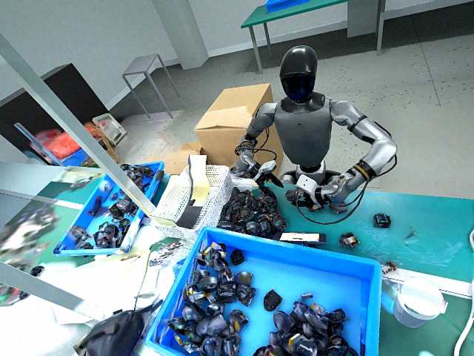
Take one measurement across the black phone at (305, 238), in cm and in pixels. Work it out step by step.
Real size ≈ 17.8 cm
Opposite edges: (274, 237), (326, 239)
Apparent size = sqrt((326 - 274)^2 + (239 - 237)^2) = 52 px
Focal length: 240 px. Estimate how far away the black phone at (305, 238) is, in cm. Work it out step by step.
Distance from the camera = focal length * real size / apparent size = 240 * 17.8 / 52 = 82.2 cm
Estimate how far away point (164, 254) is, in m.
1.045
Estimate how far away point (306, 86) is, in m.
0.755
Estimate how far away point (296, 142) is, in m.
0.928
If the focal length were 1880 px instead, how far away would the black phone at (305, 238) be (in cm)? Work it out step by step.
Distance from the camera = focal length * real size / apparent size = 1880 * 17.8 / 52 = 643.5 cm
